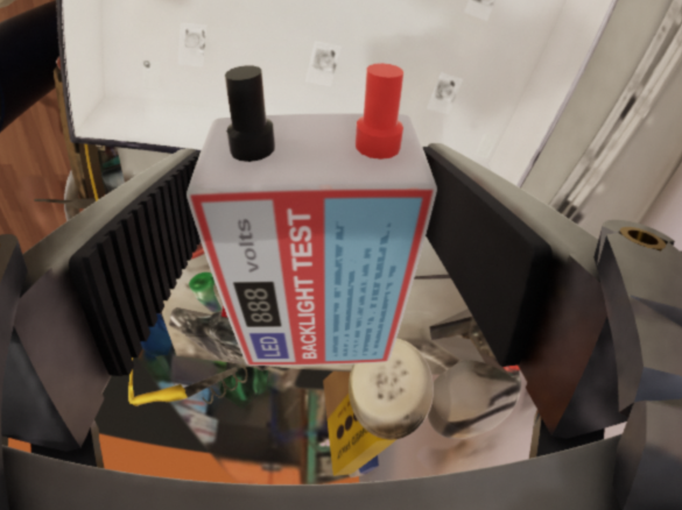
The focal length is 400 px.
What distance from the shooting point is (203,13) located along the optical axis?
0.306 m

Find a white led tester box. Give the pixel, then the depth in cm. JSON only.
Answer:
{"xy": [295, 222], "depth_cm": 9.2}

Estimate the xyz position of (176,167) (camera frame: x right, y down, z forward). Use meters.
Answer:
(-0.037, -0.020, 0.083)

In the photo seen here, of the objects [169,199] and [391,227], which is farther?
[391,227]

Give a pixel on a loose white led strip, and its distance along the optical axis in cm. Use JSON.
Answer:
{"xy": [591, 150], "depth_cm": 42.6}

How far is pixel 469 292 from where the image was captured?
0.069 meters

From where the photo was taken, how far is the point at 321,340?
13.5cm

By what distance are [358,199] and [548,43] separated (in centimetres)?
38.7

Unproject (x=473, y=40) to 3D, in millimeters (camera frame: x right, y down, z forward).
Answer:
(131, -210, 338)

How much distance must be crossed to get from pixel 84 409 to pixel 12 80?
665 millimetres

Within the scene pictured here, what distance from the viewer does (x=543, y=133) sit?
39.1 cm

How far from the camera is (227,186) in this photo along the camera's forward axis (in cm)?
8.3

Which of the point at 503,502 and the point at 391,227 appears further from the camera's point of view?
the point at 391,227

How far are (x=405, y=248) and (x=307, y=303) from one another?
35mm

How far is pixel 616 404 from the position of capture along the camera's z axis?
0.136 ft

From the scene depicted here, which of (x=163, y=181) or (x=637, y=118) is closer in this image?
(x=163, y=181)

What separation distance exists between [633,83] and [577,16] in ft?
0.419

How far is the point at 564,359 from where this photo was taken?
0.043 metres

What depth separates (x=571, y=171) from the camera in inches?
17.72
